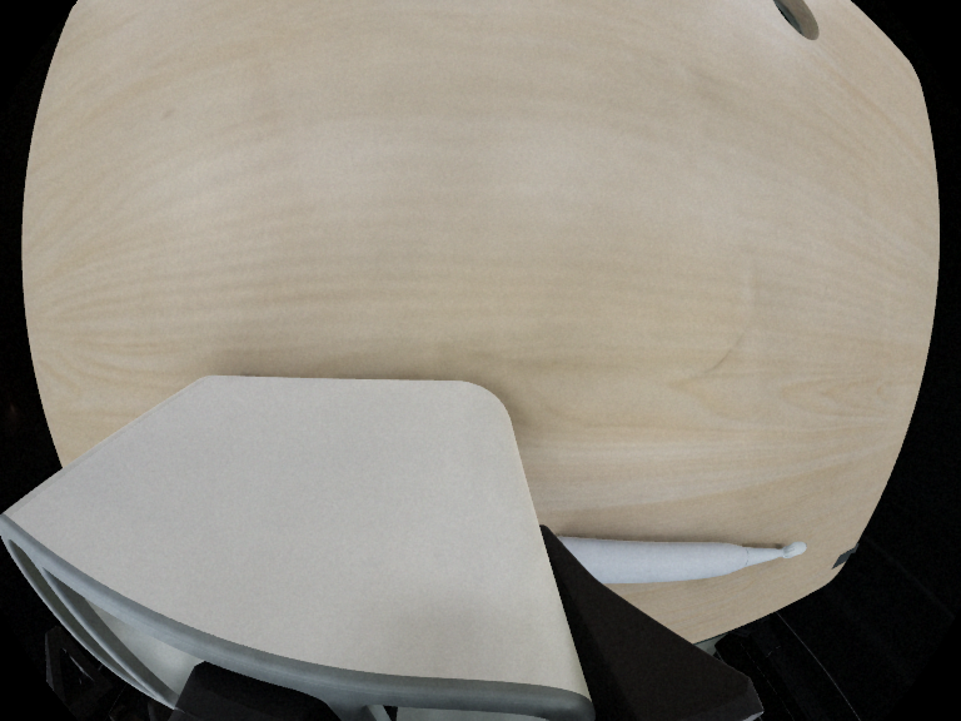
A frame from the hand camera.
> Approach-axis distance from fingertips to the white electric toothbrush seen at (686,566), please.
roughly 1.6 in
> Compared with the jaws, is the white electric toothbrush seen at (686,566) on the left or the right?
right
